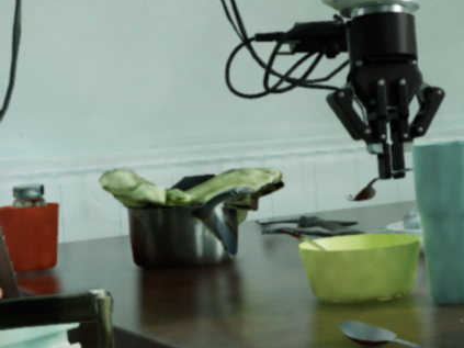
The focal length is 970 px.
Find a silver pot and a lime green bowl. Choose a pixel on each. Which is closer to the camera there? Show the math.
Silver pot: pixel (185, 228), depth ≈ 119.3 cm
Lime green bowl: pixel (392, 259), depth ≈ 88.8 cm
Compare the depths: 88.8 < 119.3
Closer: lime green bowl
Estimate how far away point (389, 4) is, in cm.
102.8
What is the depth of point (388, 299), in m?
0.90
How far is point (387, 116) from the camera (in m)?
1.06
